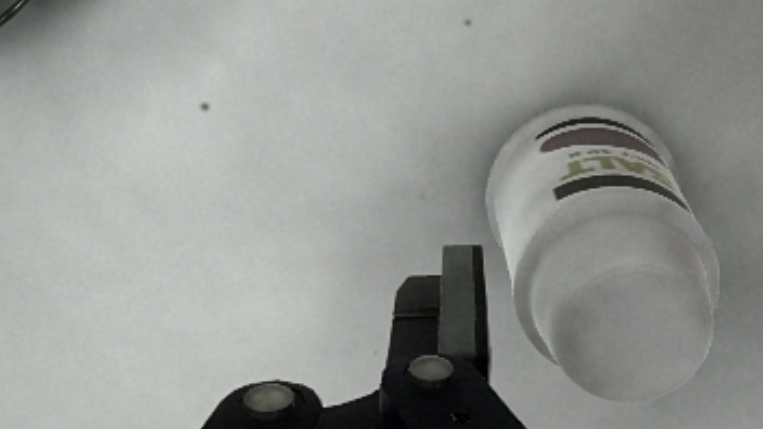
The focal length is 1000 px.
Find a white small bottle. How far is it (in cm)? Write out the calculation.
Pixel: (586, 170)
Edge pixels: (511, 284), (697, 222)
Size in the image = sqrt((697 - 511)^2 + (284 - 222)^2) = 196 px
True size: about 3.7 cm
Distance from the camera = focal length * true size / size in the image = 1000 * 3.7 / 196 = 18.9 cm
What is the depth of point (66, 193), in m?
0.24
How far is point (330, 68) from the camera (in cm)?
22.9
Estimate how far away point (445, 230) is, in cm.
24.1
